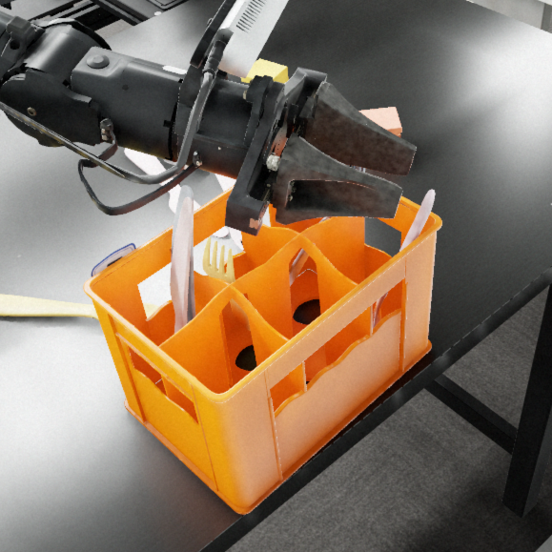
Could you estimate how far the white pink utensil at (420,215) is from the camera?
(a) 0.26 m
(b) 0.52 m
(b)
Where along the depth axis is the orange cutlery holder at (238,452), counting from the camera?
(a) 0.89 m
(b) 0.49 m
(b)
What is the depth value of the yellow spoon at (13,309)?
(a) 1.21 m
(b) 0.68 m
(b)
Tell me whether the point at (314,12) is closer to the camera than the pale pinkish-grey knife at (181,272).
(a) Yes
(b) No
(b)
Would the point at (500,365) be farther from the viewpoint than the point at (363,303)?
(a) Yes
(b) No
(a)
